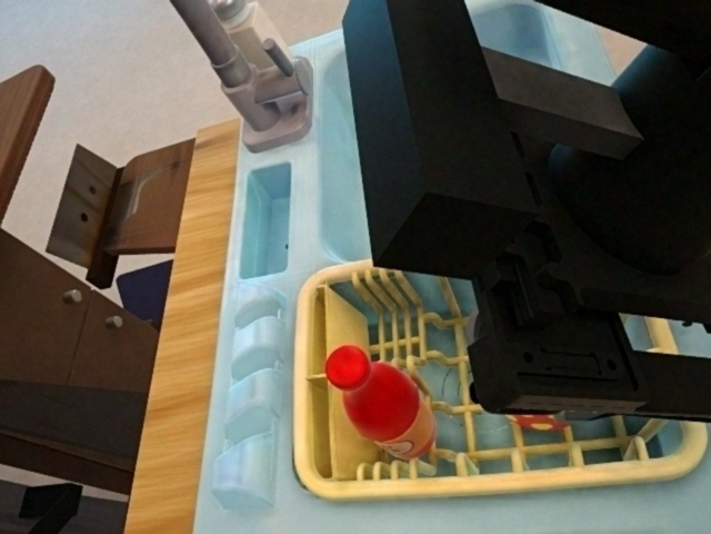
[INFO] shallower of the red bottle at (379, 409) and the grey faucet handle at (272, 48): the red bottle
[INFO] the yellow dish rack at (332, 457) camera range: 0.27 m
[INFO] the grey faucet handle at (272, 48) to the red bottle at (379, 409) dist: 0.23 m
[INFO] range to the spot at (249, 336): 0.30 m
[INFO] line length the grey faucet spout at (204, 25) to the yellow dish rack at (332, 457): 0.26 m
